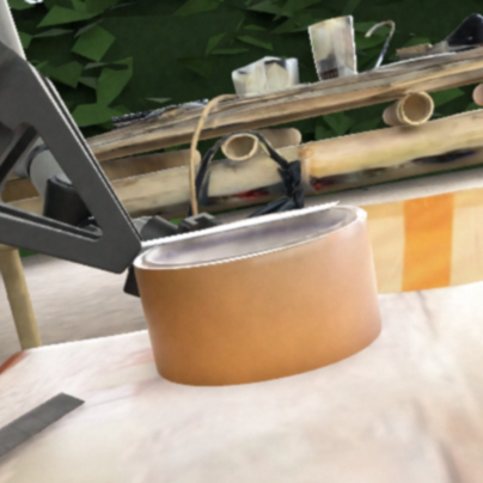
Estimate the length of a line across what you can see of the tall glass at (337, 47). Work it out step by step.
Actual span ≈ 6.3 cm
Opposite edges: (313, 52), (353, 44)
Apparent span = √((353 - 313)² + (52 - 44)²) = 41 px
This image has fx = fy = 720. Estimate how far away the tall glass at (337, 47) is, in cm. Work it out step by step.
Depth = focal length · actual span / apparent span = 720 · 6.3 / 41 = 110.6 cm
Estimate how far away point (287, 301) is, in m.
0.23
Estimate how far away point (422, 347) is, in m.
0.24
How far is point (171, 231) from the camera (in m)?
0.81
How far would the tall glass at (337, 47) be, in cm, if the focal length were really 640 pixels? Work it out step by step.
Depth = focal length · actual span / apparent span = 640 · 6.3 / 41 = 98.3 cm
